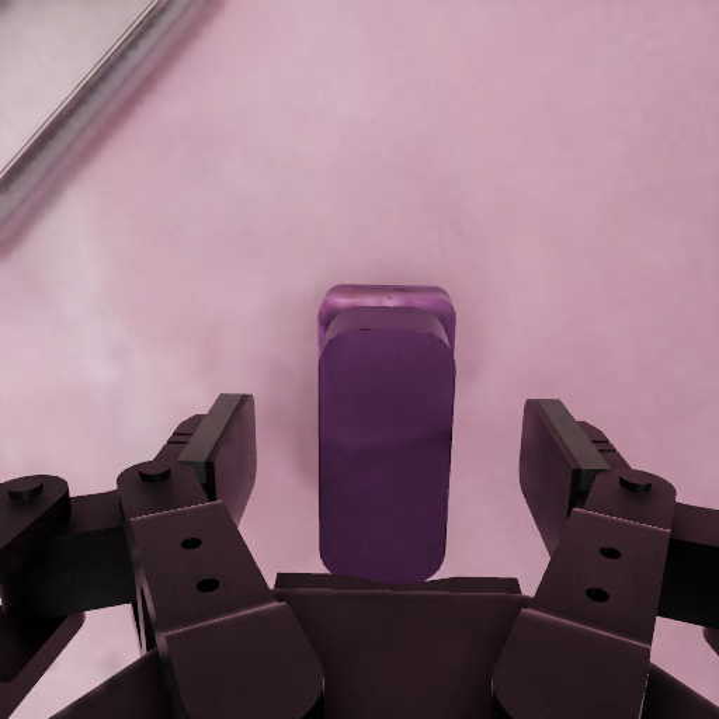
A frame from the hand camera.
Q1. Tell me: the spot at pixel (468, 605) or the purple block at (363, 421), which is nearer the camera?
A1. the spot at pixel (468, 605)

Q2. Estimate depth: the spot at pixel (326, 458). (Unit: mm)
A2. 147 mm

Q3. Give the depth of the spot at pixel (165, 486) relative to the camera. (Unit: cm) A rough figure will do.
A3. 11 cm

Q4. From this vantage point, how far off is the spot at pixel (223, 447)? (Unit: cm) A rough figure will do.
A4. 13 cm

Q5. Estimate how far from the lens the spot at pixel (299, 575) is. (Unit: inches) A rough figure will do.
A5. 3 in

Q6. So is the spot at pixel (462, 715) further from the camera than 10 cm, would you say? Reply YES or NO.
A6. NO

